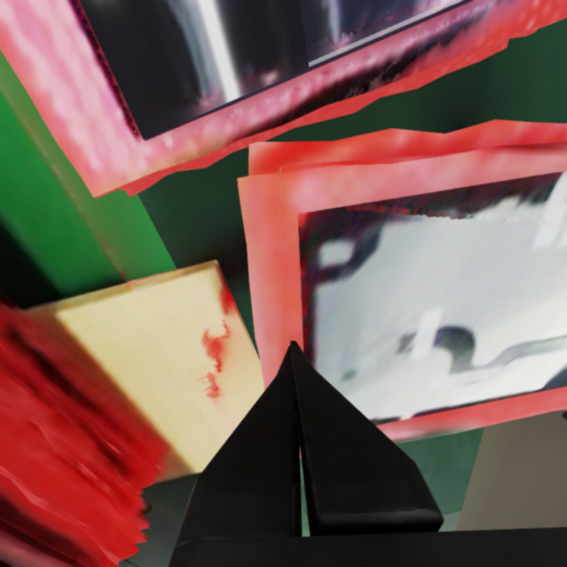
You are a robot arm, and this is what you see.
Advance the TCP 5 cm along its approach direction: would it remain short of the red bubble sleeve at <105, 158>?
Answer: no
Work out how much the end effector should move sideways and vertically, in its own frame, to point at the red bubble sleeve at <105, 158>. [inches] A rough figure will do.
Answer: left: 4 in / up: 4 in
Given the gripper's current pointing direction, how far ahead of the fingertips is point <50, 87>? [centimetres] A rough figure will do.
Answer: approximately 3 cm
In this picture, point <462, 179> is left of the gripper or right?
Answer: right
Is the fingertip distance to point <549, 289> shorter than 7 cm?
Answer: no
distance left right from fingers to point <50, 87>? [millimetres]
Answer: left: 109 mm
